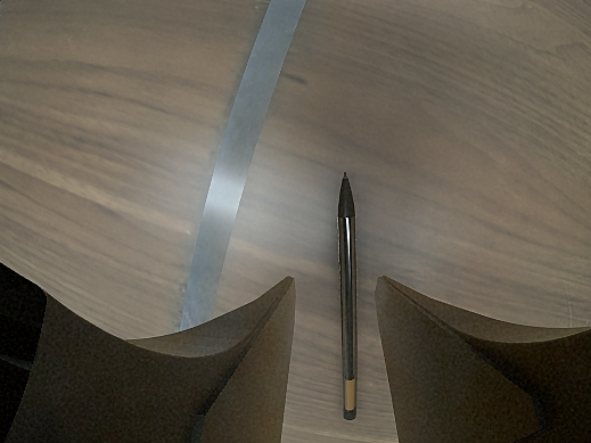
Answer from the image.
### Would you say the point at (440, 187) or the point at (273, 391) is farther from the camera?
the point at (440, 187)

### How far from the camera would you say the point at (543, 109) is in inches? Roughly is fine.
5 inches

### Range to the dark pen @ (349, 280) in inches? Roughly is fine.
6 inches

